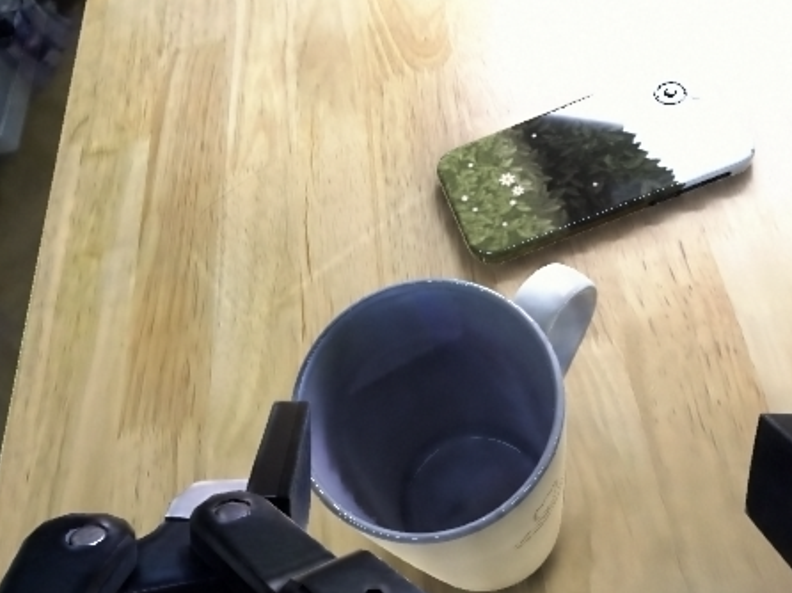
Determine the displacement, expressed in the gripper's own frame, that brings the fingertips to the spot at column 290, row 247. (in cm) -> Measured from the fingertips in the gripper frame, the spot at column 290, row 247 lies 7.9 centimeters to the left, 2.9 centimeters down and 27.8 centimeters forward.
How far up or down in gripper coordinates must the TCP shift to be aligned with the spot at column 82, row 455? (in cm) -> The up/down offset of the spot at column 82, row 455 from the tool axis, in gripper coordinates, is 12.6 centimeters down.
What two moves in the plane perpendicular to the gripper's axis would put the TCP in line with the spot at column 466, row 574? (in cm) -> Move the gripper 0.1 centimeters to the right and 9.7 centimeters down.
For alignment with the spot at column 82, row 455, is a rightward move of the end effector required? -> no
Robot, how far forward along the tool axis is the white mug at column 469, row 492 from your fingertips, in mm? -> Close to 152 millimeters.
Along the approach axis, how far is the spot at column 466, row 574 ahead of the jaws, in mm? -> 85 millimeters more.
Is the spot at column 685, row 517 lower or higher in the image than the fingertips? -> The spot at column 685, row 517 is lower in the image.
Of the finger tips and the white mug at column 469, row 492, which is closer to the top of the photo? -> The finger tips are nearer the top of the photo than the white mug at column 469, row 492.
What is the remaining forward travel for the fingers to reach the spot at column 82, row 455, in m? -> Approximately 0.217 meters.
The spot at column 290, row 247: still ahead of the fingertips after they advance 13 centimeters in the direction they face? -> yes
